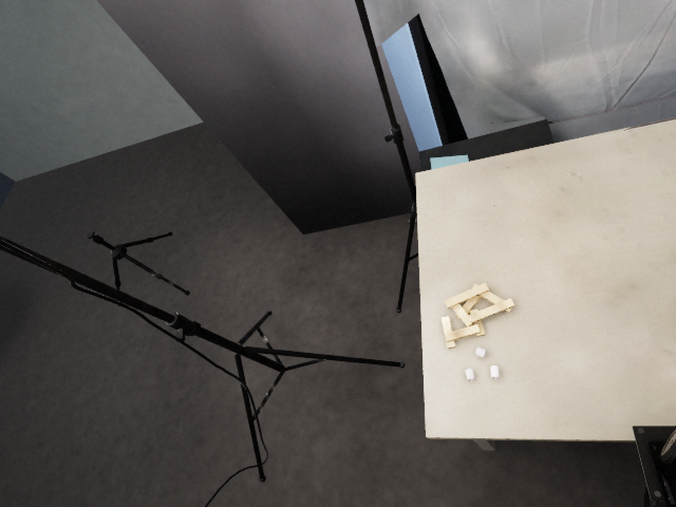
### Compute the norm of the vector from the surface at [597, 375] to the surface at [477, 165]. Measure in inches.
about 23.2 in

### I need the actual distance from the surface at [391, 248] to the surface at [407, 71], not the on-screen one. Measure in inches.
about 34.4 in

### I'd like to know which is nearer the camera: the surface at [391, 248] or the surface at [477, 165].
the surface at [477, 165]

